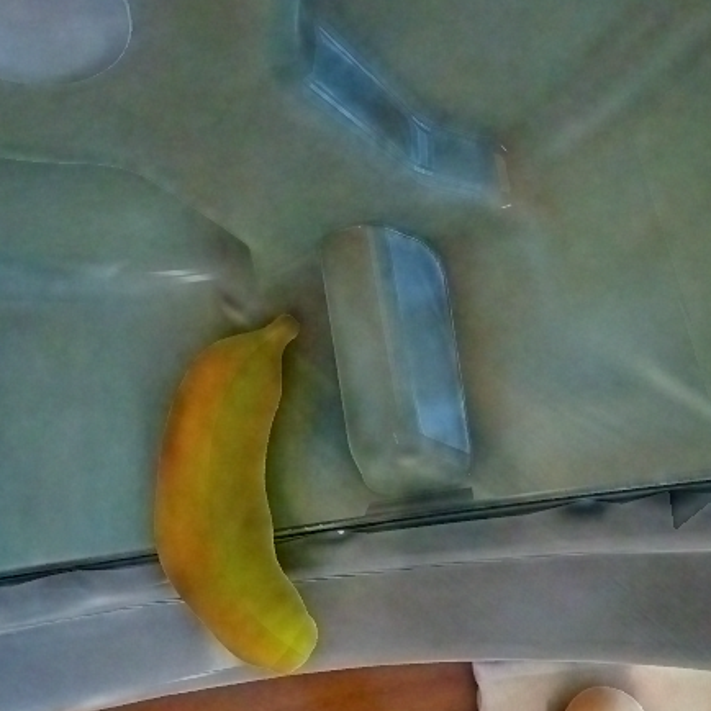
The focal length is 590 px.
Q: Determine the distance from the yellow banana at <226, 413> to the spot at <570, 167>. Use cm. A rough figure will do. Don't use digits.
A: Ten centimetres.
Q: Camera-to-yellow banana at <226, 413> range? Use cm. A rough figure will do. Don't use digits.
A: Fifteen centimetres.
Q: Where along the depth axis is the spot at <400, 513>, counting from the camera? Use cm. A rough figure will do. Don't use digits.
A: Sixteen centimetres.
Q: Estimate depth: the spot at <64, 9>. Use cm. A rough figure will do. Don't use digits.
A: Eight centimetres.
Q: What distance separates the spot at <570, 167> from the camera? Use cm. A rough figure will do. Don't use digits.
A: Fourteen centimetres.
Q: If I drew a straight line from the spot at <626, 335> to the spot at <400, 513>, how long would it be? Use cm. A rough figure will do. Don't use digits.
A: Seven centimetres.
